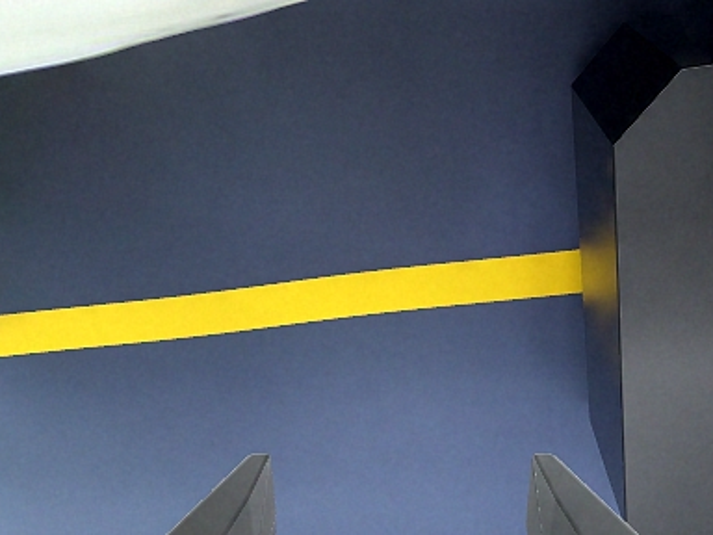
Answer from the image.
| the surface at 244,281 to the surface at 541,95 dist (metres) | 0.453 |
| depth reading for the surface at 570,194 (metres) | 1.016 |
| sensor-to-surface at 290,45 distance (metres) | 0.950 |
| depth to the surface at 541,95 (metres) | 0.961 |
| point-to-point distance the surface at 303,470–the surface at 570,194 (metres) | 0.580 |
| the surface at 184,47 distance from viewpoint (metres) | 0.958 |
